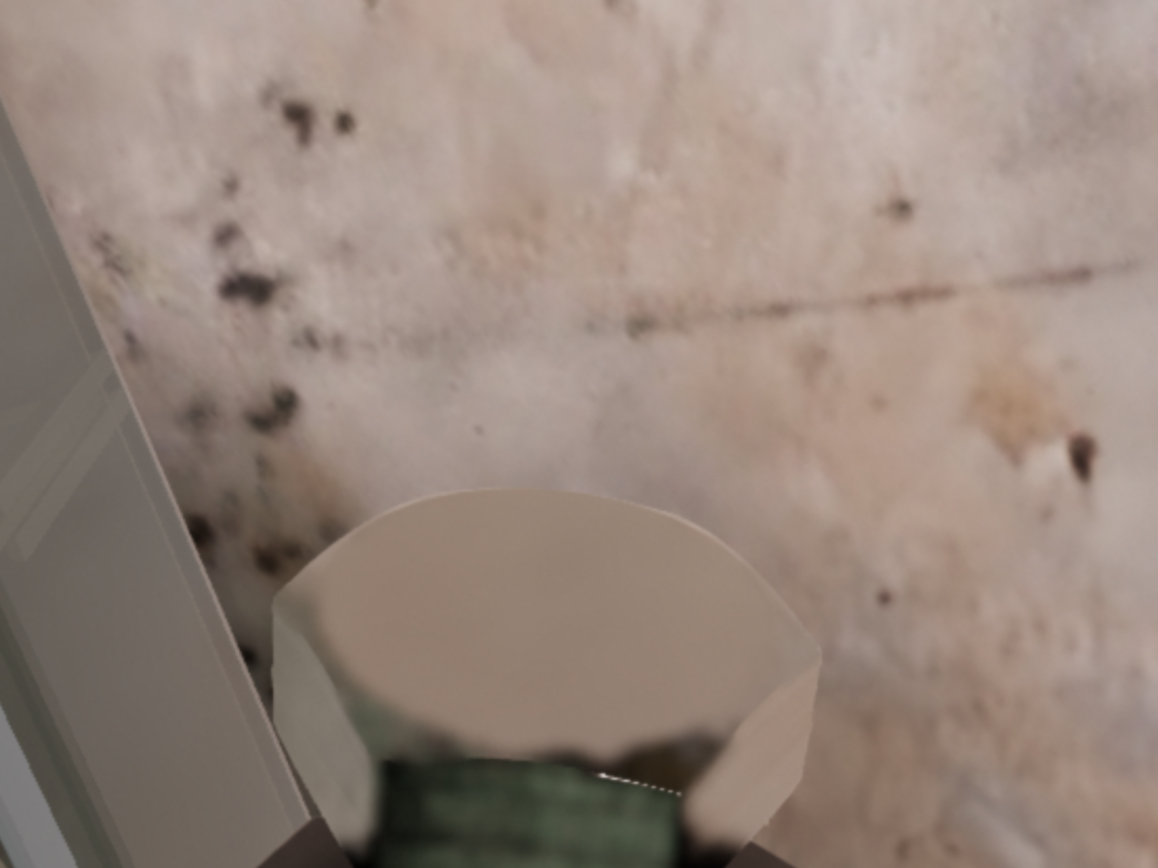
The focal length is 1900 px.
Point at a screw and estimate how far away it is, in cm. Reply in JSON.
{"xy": [631, 644], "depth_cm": 9.0}
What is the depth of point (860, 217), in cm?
15.1
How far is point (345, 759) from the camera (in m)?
0.088
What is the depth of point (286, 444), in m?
0.165
